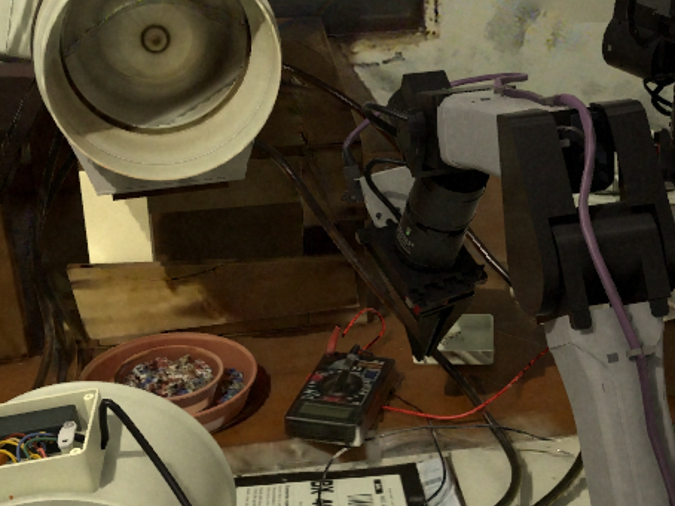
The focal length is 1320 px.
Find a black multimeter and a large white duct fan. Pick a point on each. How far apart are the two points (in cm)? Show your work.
Black multimeter: at (360, 383), depth ≈ 122.7 cm
Large white duct fan: at (140, 104), depth ≈ 120.3 cm
Gap across the image ≈ 32.5 cm
Depth gap = 122.7 - 120.3 = 2.4 cm
Total distance = sqrt(gap across the image^2 + depth gap^2) = sqrt(32.5^2 + 2.4^2) = 32.6 cm
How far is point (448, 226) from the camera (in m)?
1.09
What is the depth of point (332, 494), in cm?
115.6
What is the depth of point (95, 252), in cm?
131.6
